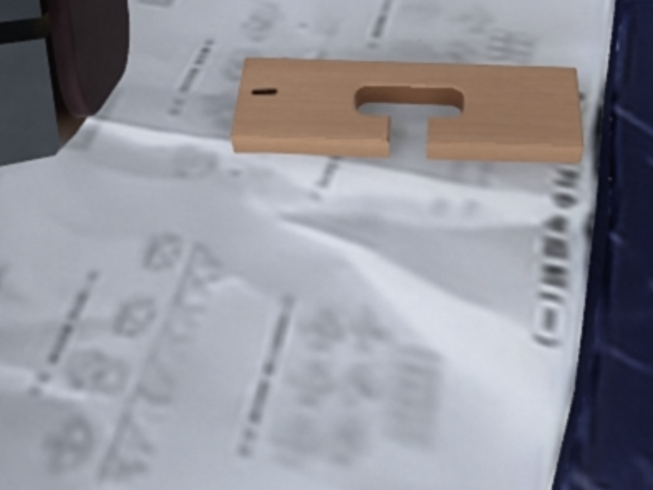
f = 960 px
Of the two, the spot at pixel <350, 17> and the spot at pixel <324, 378>, the one nearest the camera is the spot at pixel <324, 378>.
From where the picture was taken, the spot at pixel <388, 393> is about 22 cm away.
The spot at pixel <154, 115> is at a depth of 27 cm.
Along the camera's viewing axis, the spot at pixel <2, 391> is 23 cm out.
In this image, the depth of the spot at pixel <315, 252> is roughly 24 cm.
The distance between the lens and the spot at pixel <398, 346> is 22 cm.
The straight-line distance between the spot at pixel <2, 391> and the spot at pixel <324, 378> is 7 cm.
